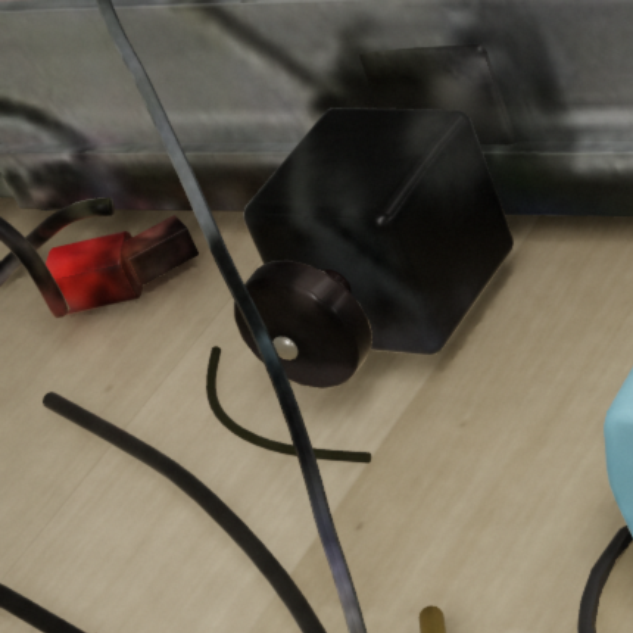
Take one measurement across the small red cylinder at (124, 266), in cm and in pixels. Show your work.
Actual size ≈ 2.3 cm
Edges: (115, 232), (133, 300)
Size in pixels = √((133 - 115)² + (300 - 232)²) = 70 px
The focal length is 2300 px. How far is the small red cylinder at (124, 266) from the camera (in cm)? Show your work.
Distance = focal length · actual size / size in pixels = 2300 · 2.3 / 70 = 75.6 cm
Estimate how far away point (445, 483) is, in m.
0.65
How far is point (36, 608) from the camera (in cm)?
63.2
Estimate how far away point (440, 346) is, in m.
0.66
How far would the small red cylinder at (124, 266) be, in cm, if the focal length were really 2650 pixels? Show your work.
Distance = focal length · actual size / size in pixels = 2650 · 2.3 / 70 = 87.1 cm
